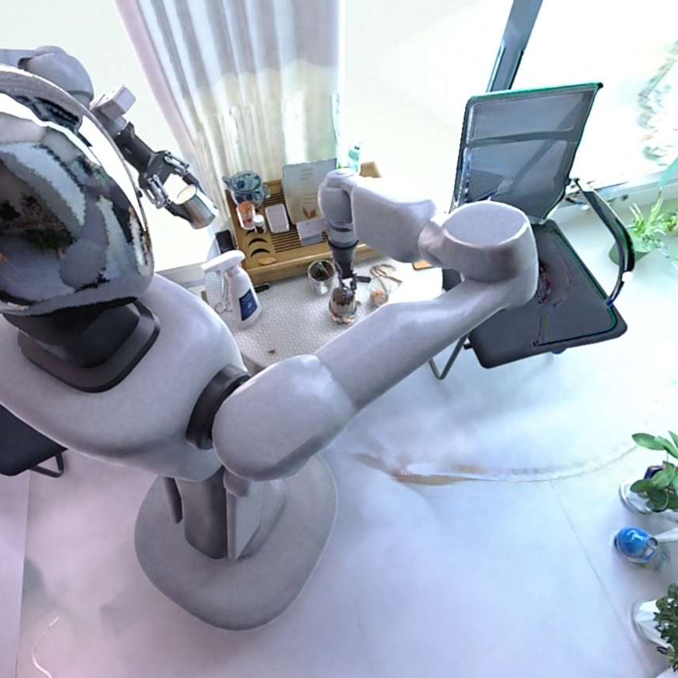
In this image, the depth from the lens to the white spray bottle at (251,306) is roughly 43.0in.
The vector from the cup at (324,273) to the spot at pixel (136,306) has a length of 30.1in.
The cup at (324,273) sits 47.1in from the camera.
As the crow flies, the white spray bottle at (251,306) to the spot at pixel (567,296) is 42.0in.
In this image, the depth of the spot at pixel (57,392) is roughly 17.3in.
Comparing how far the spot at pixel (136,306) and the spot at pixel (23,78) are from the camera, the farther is the spot at pixel (136,306).
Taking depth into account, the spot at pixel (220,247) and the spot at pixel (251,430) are 35.9in apart.
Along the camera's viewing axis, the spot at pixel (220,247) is 48.8in out.
